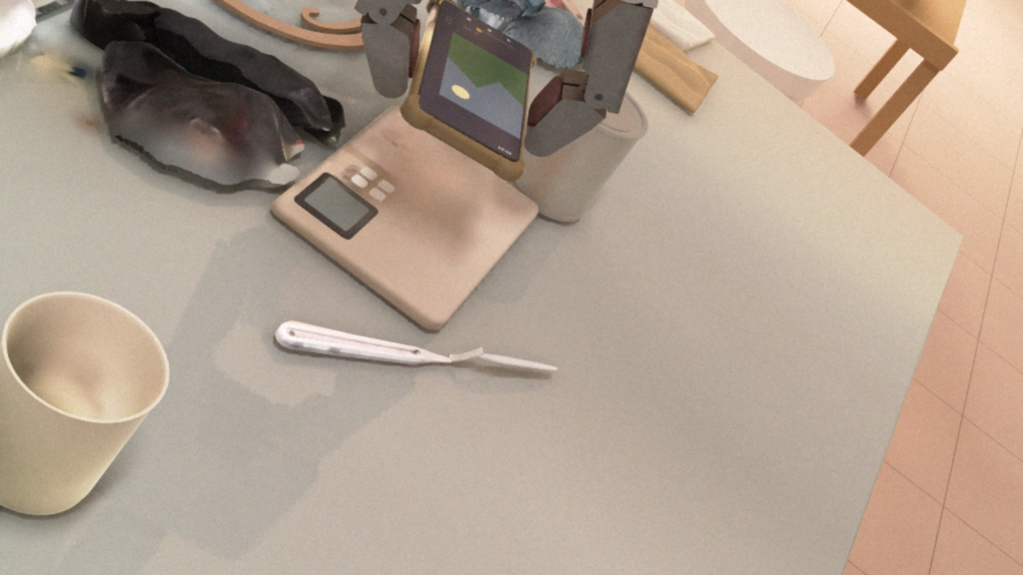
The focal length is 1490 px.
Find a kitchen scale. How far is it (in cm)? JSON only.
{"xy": [430, 212], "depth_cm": 95.1}
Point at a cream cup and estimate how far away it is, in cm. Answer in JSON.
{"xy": [70, 343], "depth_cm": 66.9}
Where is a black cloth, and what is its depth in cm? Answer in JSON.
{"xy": [152, 67], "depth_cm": 89.5}
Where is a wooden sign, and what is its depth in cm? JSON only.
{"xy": [262, 18], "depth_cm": 101.6}
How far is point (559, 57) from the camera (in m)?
1.19
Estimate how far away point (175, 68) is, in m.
0.91
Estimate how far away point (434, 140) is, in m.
1.01
